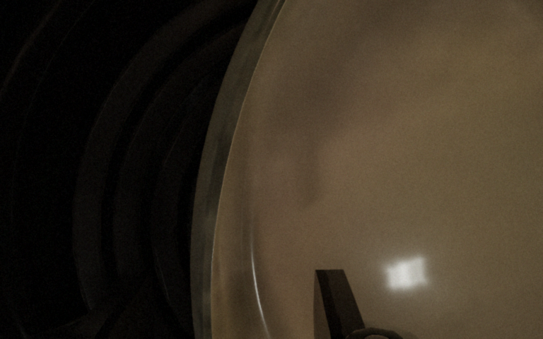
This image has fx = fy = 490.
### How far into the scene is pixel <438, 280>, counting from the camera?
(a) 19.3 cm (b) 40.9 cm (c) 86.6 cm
a

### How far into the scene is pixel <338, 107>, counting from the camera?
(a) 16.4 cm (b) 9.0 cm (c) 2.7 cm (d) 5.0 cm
a

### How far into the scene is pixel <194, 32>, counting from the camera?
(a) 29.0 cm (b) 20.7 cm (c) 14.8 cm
c

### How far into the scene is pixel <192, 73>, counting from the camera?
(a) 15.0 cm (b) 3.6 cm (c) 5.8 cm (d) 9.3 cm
a

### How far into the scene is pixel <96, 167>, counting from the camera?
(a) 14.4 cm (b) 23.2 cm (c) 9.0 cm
a

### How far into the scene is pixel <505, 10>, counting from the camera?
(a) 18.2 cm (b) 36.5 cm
a

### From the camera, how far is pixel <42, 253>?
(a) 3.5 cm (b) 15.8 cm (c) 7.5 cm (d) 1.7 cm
b

